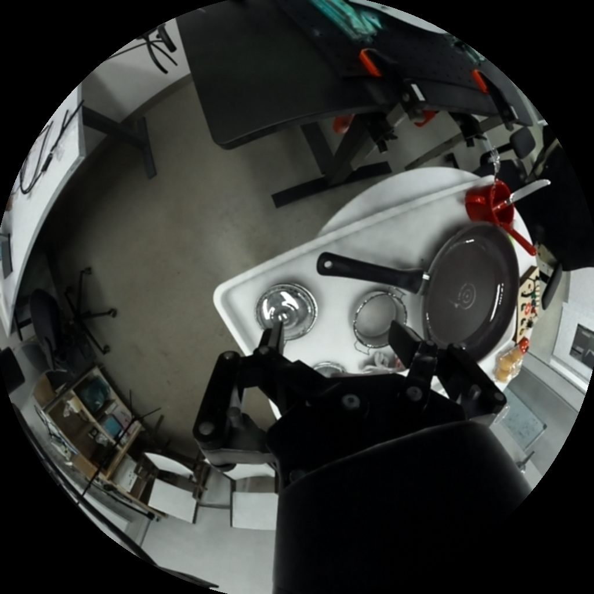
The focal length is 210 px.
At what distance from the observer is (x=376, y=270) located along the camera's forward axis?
26.0cm

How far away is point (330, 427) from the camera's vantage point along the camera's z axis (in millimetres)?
63

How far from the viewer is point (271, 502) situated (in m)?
0.95

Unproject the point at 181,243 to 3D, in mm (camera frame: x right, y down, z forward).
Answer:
(-646, -300, 1026)

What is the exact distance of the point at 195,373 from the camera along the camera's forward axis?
49.77 inches

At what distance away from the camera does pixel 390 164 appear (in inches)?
35.95

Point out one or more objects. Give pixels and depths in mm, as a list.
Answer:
- mesh office chair (62, 337): 670 mm
- black frying pan (468, 263): 330 mm
- silver lid (273, 307): 314 mm
- silver pot (366, 329): 369 mm

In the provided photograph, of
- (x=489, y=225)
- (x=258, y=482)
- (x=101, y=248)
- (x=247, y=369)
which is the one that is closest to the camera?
(x=247, y=369)

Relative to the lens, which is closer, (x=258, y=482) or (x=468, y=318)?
(x=468, y=318)

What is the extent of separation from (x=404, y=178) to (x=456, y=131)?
136.5 cm

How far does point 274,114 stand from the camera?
0.15 metres

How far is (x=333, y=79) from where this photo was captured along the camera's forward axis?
132mm

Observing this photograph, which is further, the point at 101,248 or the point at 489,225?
the point at 101,248

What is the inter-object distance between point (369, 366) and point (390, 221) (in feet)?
0.87

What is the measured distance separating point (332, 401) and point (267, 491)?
188.8 centimetres

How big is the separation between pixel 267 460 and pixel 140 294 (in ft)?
4.77

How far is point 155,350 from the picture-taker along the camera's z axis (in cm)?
121.7

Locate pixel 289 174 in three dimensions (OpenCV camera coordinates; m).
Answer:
(-0.040, -0.620, 0.939)
